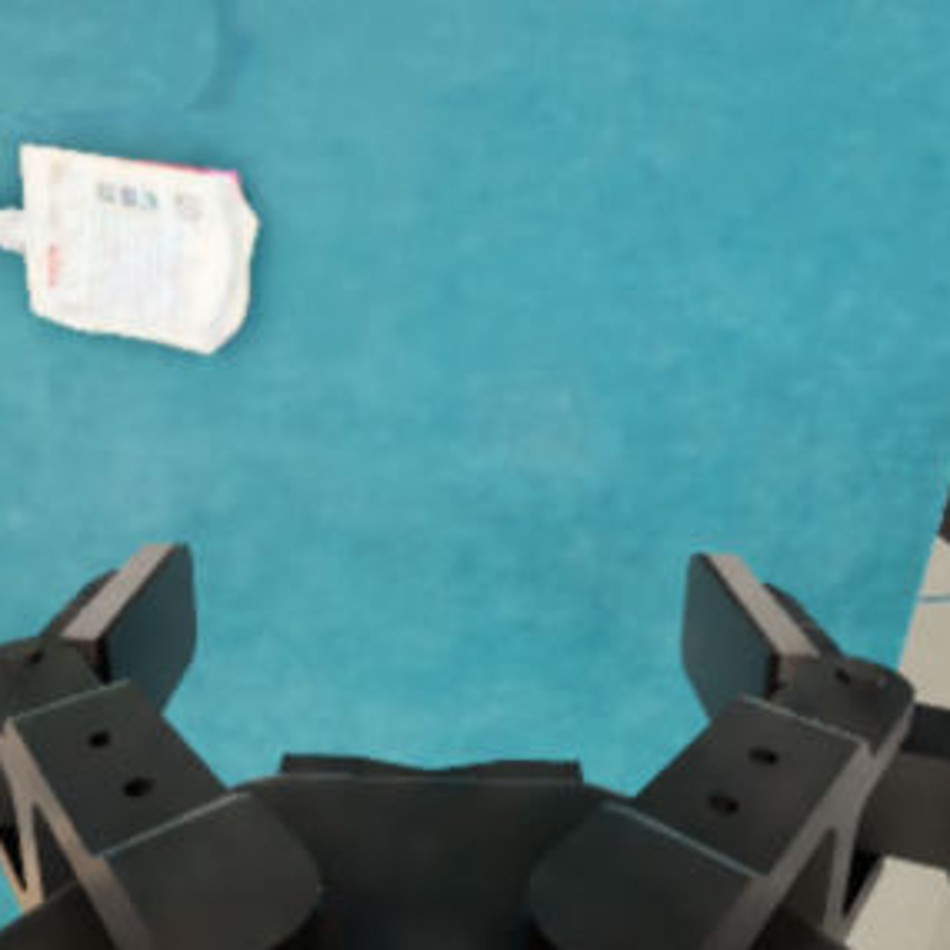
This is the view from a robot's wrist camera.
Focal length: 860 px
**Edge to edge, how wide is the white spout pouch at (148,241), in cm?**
8.0

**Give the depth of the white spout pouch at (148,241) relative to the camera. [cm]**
38.8

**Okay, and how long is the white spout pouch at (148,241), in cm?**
11.6

